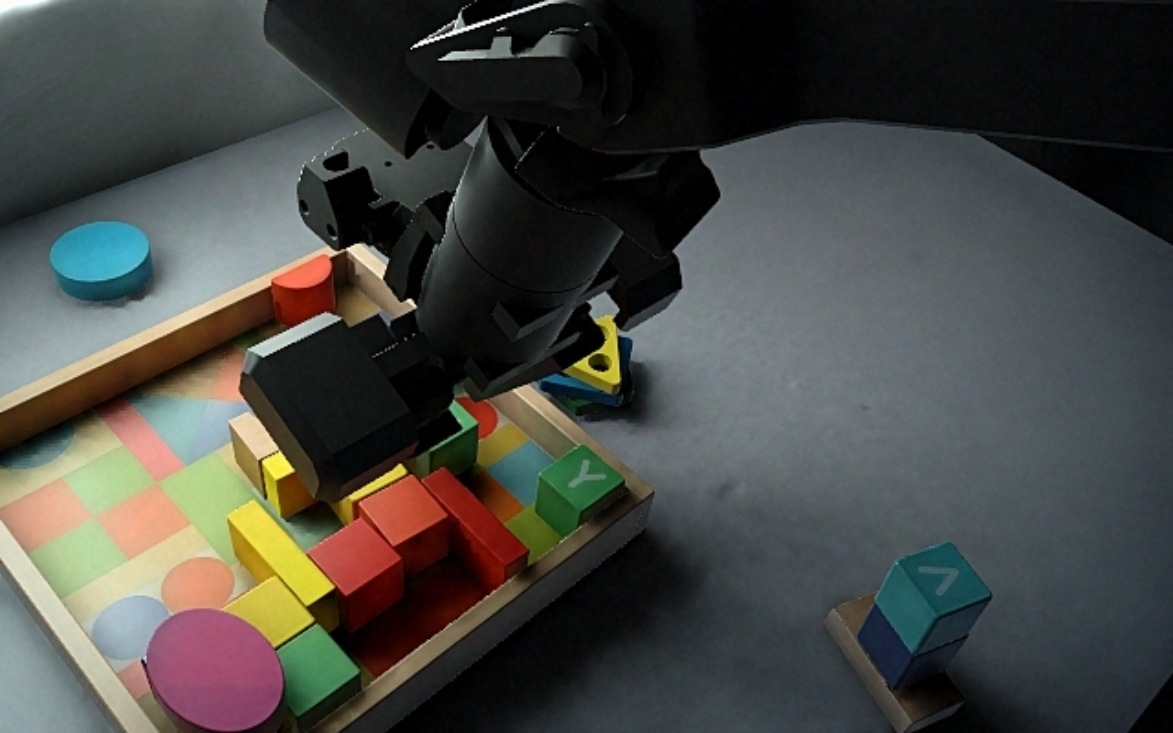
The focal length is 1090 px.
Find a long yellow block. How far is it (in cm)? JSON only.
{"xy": [261, 543], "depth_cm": 45.5}
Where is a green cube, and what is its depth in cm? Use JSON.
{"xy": [581, 482], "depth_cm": 49.5}
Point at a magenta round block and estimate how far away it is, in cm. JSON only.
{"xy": [198, 647], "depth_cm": 40.3}
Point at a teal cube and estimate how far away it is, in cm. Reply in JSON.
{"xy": [946, 594], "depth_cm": 42.7}
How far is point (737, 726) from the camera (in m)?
0.459
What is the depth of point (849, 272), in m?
0.681
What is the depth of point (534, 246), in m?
0.346
